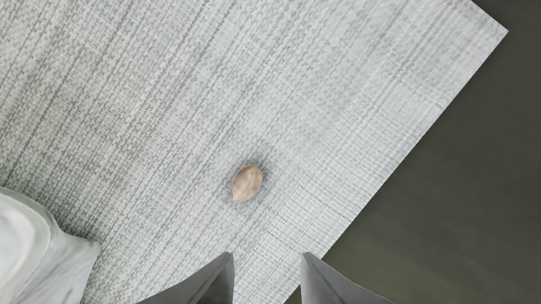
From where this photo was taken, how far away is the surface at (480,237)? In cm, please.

About 18.5 cm from the camera.

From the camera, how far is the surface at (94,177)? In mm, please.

It's 172 mm away.

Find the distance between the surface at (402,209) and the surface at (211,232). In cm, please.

Around 9.8 cm.

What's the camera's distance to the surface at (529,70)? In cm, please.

It's roughly 16.9 cm from the lens.

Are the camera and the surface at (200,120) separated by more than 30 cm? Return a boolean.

False

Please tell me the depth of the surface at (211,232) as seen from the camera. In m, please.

The camera is 0.179 m from the surface at (211,232).

